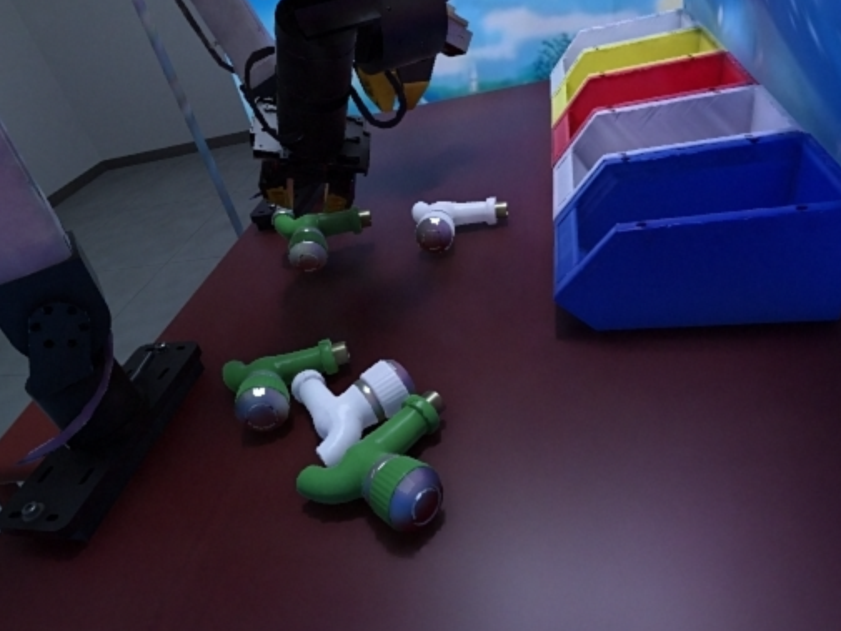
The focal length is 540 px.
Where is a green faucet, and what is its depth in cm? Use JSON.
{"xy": [397, 496], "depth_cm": 29.6}
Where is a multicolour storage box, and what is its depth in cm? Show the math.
Location: (666, 195)
Opposite edges: (553, 173), (835, 161)
Size in the image = √((835 − 553)² + (173 − 161)²) = 282 px
Real size ≈ 22.3 cm
Depth = focal length × real size / size in the image = 540 × 22.3 / 282 = 42.7 cm
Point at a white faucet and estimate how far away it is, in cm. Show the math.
Location: (397, 383)
Opposite edges: (313, 419), (411, 378)
Size in the image = √((411 − 313)² + (419 − 378)²) = 106 px
Real size ≈ 7.4 cm
Depth = focal length × real size / size in the image = 540 × 7.4 / 106 = 37.7 cm
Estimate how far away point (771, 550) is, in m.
0.262
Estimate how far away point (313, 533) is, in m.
0.336
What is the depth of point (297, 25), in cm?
36.3
